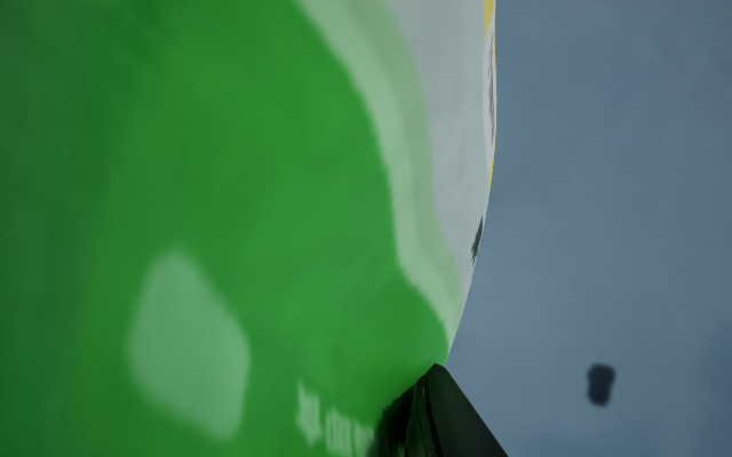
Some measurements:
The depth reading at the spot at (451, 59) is 7 centimeters.
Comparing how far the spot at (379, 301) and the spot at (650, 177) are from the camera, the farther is the spot at (650, 177).
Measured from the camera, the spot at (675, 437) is 25 centimeters away.
